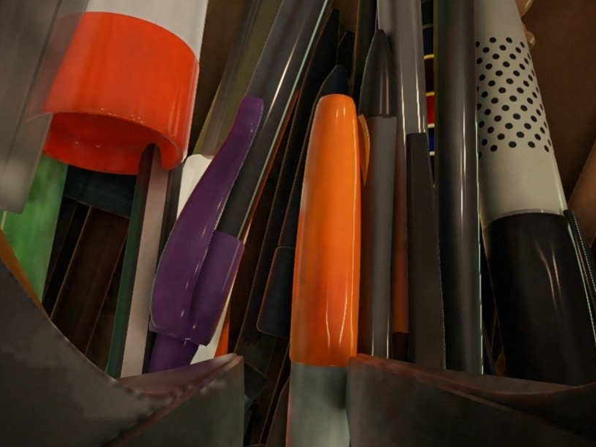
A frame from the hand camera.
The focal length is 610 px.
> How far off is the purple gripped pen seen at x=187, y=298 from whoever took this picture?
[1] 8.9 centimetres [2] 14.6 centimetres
1
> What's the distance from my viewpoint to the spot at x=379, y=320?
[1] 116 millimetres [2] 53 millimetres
1
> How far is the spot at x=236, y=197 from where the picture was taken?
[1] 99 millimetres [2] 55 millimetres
1
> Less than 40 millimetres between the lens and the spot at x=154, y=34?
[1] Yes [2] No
2
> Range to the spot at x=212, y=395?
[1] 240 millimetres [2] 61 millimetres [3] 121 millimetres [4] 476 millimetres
2
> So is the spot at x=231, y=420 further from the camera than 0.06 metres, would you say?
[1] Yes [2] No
1
